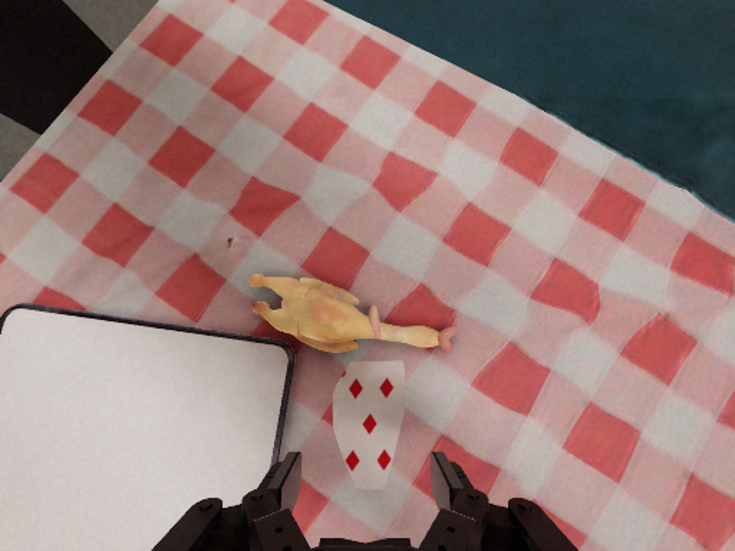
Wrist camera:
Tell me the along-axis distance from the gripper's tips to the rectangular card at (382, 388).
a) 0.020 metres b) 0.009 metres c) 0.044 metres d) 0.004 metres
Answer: c) 0.044 metres
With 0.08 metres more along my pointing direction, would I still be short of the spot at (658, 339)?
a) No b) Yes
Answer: a) No
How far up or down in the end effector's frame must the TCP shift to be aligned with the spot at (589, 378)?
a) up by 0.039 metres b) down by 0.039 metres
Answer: a) up by 0.039 metres
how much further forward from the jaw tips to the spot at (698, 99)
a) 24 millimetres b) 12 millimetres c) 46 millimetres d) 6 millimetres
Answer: c) 46 millimetres
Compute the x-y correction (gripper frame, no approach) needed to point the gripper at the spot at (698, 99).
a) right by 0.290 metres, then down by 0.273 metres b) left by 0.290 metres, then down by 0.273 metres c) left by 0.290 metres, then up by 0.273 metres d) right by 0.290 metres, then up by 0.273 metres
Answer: d) right by 0.290 metres, then up by 0.273 metres
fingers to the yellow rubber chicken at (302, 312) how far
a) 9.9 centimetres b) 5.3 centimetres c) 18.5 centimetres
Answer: a) 9.9 centimetres
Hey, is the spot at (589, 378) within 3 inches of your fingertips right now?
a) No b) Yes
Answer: a) No
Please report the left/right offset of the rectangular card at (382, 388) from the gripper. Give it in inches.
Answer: Right by 0.5 inches
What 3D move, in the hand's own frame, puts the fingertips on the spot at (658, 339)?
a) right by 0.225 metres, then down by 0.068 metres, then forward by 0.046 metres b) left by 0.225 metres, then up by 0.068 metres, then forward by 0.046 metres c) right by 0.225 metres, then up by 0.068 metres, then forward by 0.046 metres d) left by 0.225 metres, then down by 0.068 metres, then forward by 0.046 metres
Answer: c) right by 0.225 metres, then up by 0.068 metres, then forward by 0.046 metres
